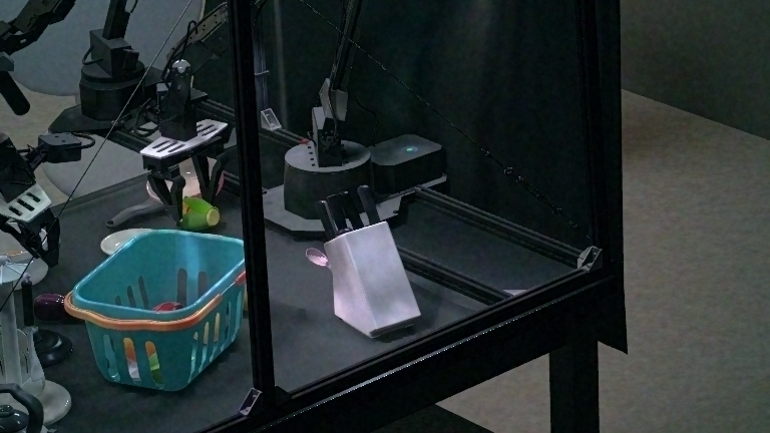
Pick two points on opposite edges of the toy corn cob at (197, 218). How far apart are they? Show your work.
Physical span ≈ 4.5 cm
Edges: (194, 230), (203, 199)
Apparent span = √((203 − 194)² + (230 − 199)²) = 32 px
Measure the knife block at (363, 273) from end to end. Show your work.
Physical span ≈ 14.3 cm
Edges: (348, 232), (385, 333)
Apparent span = √((385 − 348)² + (333 − 232)²) = 108 px
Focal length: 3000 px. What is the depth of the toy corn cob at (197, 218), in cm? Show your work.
Distance from the camera = focal length × physical span ÷ apparent span = 3000 × 4.5 ÷ 32 = 421.9 cm
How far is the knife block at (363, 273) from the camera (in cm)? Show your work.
Distance from the camera = focal length × physical span ÷ apparent span = 3000 × 14.3 ÷ 108 = 397.2 cm
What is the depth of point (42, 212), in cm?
383.2
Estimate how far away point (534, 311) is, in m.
4.02
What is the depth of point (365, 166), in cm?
428.0
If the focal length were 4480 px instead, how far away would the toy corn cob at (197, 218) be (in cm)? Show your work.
Distance from the camera = focal length × physical span ÷ apparent span = 4480 × 4.5 ÷ 32 = 630.0 cm
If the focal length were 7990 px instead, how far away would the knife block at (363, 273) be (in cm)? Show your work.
Distance from the camera = focal length × physical span ÷ apparent span = 7990 × 14.3 ÷ 108 = 1057.9 cm
